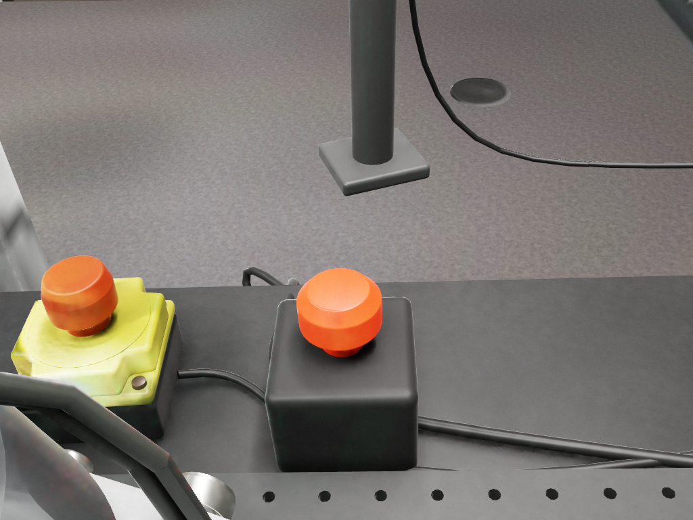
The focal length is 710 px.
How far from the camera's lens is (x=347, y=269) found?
32.0 cm

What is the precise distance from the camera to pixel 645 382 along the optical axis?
37.8 cm

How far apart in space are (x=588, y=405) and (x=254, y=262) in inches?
58.43

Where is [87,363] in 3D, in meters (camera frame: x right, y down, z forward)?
(-0.123, 0.049, 0.336)

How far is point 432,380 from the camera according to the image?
0.387m

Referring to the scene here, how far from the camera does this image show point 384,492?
1.056 feet

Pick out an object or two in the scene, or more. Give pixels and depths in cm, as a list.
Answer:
- stop button (342, 414): 31.2 cm

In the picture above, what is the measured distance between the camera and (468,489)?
0.320 meters

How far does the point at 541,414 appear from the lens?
0.365 m

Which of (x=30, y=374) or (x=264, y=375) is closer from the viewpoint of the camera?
(x=30, y=374)

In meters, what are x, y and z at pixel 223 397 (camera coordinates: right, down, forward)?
(-0.067, 0.074, 0.385)

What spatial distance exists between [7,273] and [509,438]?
548mm

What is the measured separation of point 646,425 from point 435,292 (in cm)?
14.3

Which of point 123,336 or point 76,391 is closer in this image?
point 76,391

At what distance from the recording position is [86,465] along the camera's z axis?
22.7 centimetres

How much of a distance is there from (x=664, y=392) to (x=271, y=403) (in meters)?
0.210

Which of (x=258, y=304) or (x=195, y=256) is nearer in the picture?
(x=258, y=304)

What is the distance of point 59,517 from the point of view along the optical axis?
0.143 m
